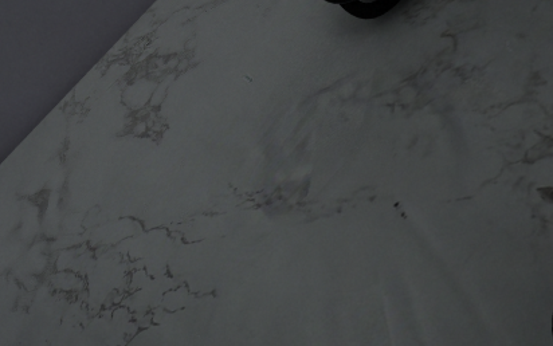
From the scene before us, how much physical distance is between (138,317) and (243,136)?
9.6 centimetres

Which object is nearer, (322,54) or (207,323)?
(207,323)

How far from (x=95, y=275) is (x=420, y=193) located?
174 mm

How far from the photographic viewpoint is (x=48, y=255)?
0.41 meters

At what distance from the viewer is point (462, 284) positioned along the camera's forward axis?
0.24 meters

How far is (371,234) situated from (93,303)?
0.491 ft

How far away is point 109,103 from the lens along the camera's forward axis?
1.535 feet

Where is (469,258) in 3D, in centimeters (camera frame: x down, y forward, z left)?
(2.7, 24.4, -6.1)

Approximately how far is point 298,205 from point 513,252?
9.7 cm

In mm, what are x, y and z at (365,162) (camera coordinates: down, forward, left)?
(-4, 299, -35)

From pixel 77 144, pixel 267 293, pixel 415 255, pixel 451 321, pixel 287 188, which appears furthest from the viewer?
pixel 77 144

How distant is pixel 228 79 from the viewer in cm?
39.8

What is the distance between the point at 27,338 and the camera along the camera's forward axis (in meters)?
0.37

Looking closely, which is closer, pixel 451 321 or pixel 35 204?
pixel 451 321

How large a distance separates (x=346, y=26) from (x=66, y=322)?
192 mm

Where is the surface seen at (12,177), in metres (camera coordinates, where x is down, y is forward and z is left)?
(0.003, 0.493, 0.170)

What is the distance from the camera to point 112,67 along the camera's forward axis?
0.50m

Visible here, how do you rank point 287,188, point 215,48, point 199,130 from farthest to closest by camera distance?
point 215,48 → point 199,130 → point 287,188

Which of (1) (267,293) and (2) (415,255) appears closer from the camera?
(2) (415,255)

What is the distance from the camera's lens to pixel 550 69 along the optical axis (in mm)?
269

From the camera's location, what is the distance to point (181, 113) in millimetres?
407

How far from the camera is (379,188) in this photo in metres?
0.29

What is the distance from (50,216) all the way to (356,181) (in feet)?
0.69
